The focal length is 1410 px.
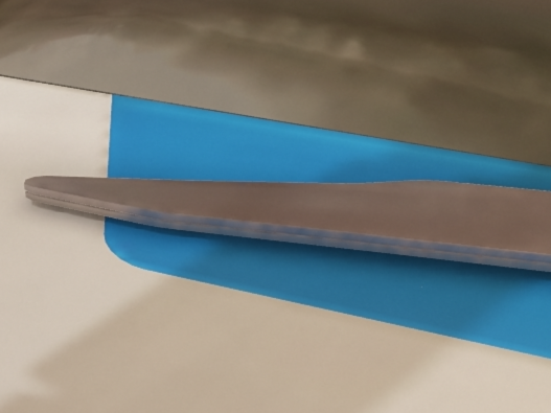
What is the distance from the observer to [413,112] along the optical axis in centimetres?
45.7

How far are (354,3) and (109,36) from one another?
96mm

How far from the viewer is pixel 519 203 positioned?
0.869ft

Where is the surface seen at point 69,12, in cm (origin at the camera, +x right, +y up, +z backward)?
(-7.4, 7.0, -50.5)

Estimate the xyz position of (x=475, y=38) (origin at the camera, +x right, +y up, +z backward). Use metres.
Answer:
(0.071, 0.060, -0.508)

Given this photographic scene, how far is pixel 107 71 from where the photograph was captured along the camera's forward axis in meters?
0.457

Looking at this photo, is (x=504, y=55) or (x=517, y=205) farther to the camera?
(x=504, y=55)

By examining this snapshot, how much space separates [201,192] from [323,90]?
19.1 cm

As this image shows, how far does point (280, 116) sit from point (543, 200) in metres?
0.186

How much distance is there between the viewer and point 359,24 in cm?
50.2

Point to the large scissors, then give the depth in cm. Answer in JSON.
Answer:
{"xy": [462, 220], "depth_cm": 26.1}

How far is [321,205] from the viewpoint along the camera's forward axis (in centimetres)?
26.7

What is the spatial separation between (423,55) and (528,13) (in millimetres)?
68

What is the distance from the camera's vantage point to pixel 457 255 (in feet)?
0.838

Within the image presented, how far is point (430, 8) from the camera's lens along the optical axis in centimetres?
52.4

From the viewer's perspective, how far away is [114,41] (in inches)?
18.54
